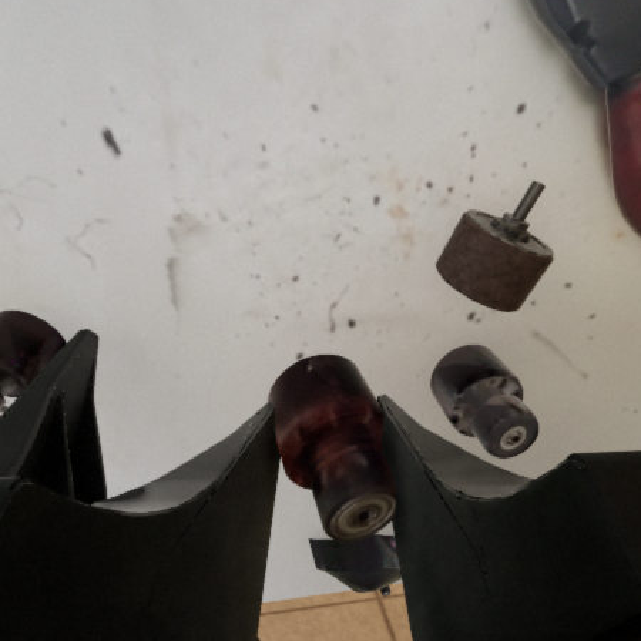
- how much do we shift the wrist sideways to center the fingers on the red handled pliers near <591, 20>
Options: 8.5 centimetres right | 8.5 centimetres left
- 8.5 centimetres right
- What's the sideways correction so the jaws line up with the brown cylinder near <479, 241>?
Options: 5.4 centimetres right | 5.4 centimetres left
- 5.4 centimetres right
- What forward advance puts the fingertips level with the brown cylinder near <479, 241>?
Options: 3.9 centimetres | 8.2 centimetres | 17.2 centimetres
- 3.9 centimetres
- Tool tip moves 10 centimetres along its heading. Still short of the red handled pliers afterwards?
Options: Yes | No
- No
